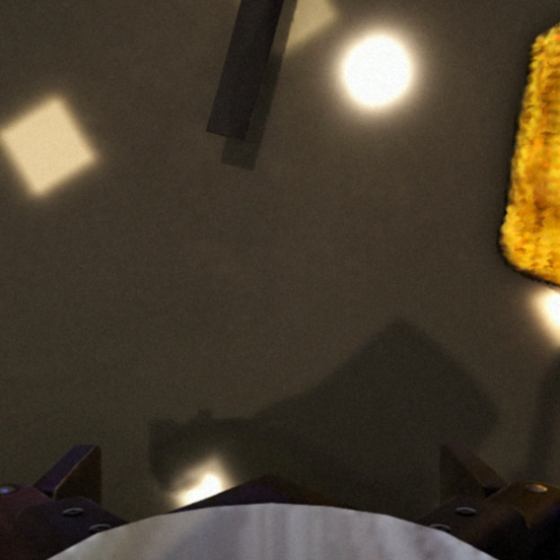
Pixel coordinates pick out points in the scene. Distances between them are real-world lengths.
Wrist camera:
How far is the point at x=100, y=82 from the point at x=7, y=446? 0.238 m
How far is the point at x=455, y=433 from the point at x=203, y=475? 0.157 m
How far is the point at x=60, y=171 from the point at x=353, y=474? 0.257 m
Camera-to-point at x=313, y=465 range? 0.419 m
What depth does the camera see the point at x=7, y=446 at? 0.439 m
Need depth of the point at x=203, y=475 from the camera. 0.428 m
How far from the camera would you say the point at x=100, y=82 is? 0.402 m
